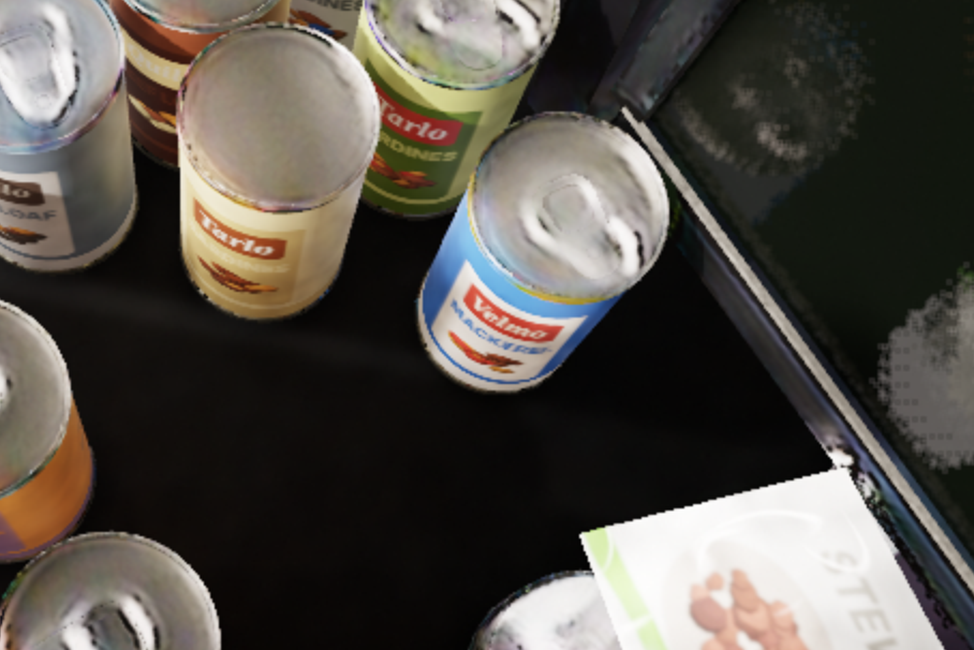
How wide is the blue can located at x=509, y=262 where the fingers would close on it? (in m) Tell me briefly. About 0.051 m, judging by the image.
Give me the depth of the blue can located at x=509, y=262. (in m) Tell me briefly. Roughly 0.344 m.
